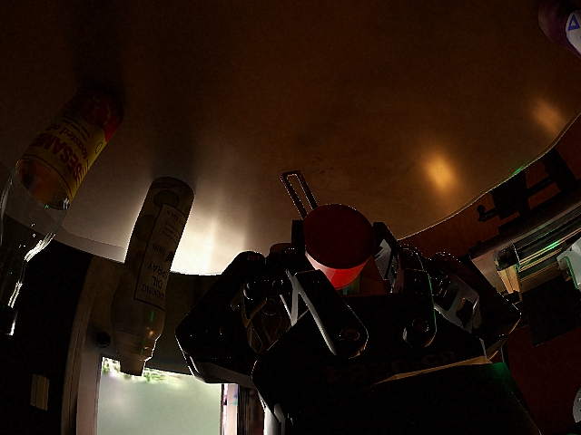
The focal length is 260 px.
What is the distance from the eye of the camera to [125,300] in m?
0.176

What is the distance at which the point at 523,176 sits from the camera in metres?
0.826

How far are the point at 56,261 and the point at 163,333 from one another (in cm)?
56.2

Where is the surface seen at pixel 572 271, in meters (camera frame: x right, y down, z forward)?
(0.574, 0.110, 0.283)

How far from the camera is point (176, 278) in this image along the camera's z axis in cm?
111.9

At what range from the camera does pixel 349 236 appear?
0.524 ft

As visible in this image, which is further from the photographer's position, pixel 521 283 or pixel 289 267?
pixel 521 283

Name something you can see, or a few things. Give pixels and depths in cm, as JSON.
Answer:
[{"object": "clear glass bottle", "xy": [55, 161], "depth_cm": 11.4}, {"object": "red round container", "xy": [335, 255], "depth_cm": 15.2}, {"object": "spray bottle", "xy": [169, 201], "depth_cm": 24.4}]

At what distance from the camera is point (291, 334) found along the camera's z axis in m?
0.079

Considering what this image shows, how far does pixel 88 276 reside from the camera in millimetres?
794

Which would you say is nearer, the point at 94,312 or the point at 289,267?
the point at 289,267

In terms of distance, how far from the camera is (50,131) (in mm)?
114

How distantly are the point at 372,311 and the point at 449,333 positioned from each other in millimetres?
32

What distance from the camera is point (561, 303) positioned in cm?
60.2

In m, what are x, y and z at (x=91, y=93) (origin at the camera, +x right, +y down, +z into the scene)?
(-0.161, -0.100, 0.146)

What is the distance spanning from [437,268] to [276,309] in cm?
87.3

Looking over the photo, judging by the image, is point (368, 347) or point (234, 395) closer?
point (368, 347)

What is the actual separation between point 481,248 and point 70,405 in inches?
53.52
